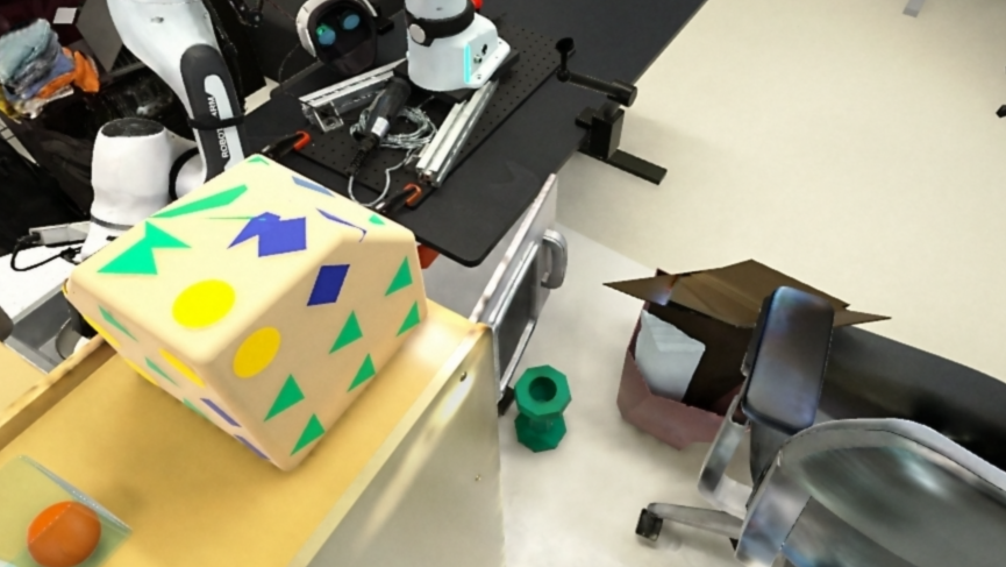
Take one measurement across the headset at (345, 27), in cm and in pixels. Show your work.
Real span: about 15.9 cm
Edge pixels: (316, 57), (369, 4)
Span in pixels = sqrt((369 - 316)^2 + (57 - 4)^2) = 75 px
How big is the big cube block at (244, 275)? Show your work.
Real span: about 19.8 cm
Edge pixels: (165, 207), (368, 382)
Span in pixels = sqrt((368 - 165)^2 + (382 - 207)^2) = 268 px
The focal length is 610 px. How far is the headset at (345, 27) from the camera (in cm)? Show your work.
Depth = focal length * real span / span in pixels = 610 * 15.9 / 75 = 129.3 cm
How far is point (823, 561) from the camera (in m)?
0.857
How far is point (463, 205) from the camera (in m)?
1.080
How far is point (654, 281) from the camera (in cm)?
120.2
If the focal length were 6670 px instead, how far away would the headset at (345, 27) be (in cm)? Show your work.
Depth = focal length * real span / span in pixels = 6670 * 15.9 / 75 = 1414.0 cm
